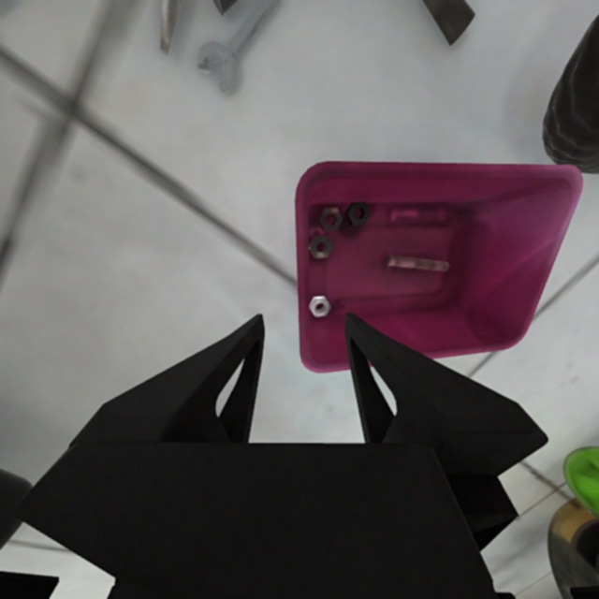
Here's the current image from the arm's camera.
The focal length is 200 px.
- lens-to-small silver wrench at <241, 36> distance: 12.5 cm
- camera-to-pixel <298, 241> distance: 11.5 cm
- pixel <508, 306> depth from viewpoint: 17.2 cm
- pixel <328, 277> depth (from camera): 18.6 cm
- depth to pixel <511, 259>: 16.6 cm
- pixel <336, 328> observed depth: 18.8 cm
